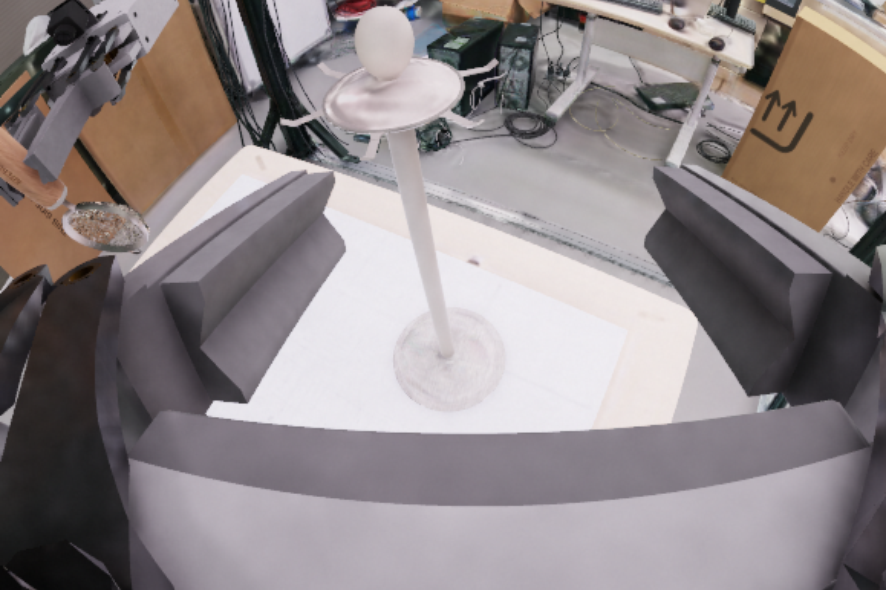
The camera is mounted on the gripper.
gripper tip distance to the utensil stand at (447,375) ... 0.433 metres
Cam view up-or-down from the tool axis for pixel (150,38) ... Up
fingertip move to pixel (68,97) ... 0.239 metres to the left, then 0.061 metres up, then 0.065 metres forward
hand move to the mesh strainer ... 0.248 metres to the left, then 0.007 metres up, then 0.046 metres forward
in-plane offset from the gripper's centerline to pixel (86,57) ... 0.250 metres to the left, then 0.086 metres up
fingertips to pixel (86,57) along approach axis ... 0.093 metres
